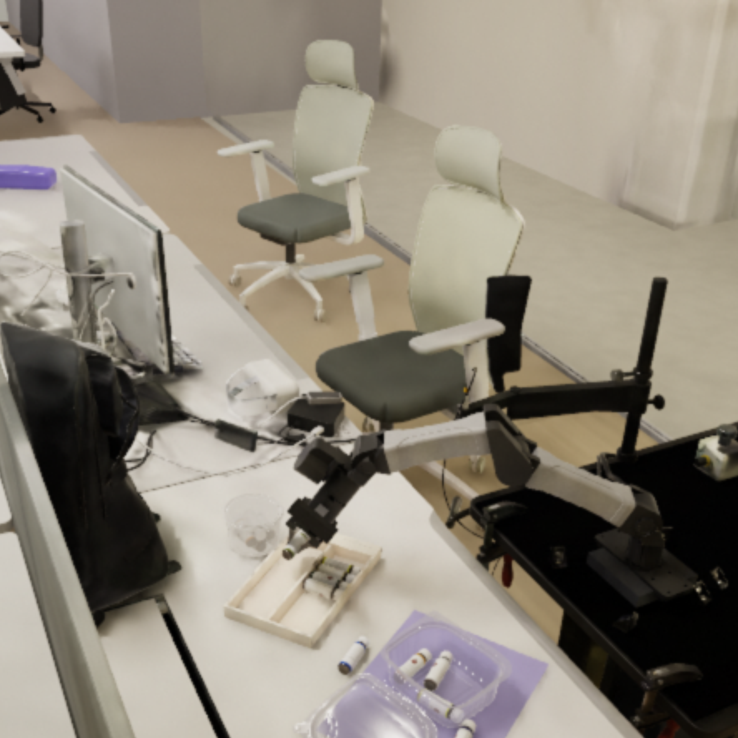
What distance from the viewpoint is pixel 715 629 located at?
166.4cm

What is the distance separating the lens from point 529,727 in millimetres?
1483

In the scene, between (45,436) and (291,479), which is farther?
(291,479)

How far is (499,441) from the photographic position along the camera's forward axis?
1.608 m

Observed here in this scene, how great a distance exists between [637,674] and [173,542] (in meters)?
0.906

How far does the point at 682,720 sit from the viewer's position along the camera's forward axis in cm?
149.8

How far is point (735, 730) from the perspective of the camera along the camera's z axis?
1.492m

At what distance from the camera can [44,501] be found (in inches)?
51.52

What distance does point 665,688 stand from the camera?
5.034 feet

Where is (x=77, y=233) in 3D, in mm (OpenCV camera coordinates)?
(-698, -323, 2290)

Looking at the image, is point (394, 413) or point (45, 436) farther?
point (394, 413)

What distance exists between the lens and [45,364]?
5.147 ft

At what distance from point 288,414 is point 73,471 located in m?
0.794

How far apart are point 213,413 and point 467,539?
112.1cm

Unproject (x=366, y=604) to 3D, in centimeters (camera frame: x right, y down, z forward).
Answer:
(-0.5, 43.2, 173.2)

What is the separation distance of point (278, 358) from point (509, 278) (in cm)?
80.9
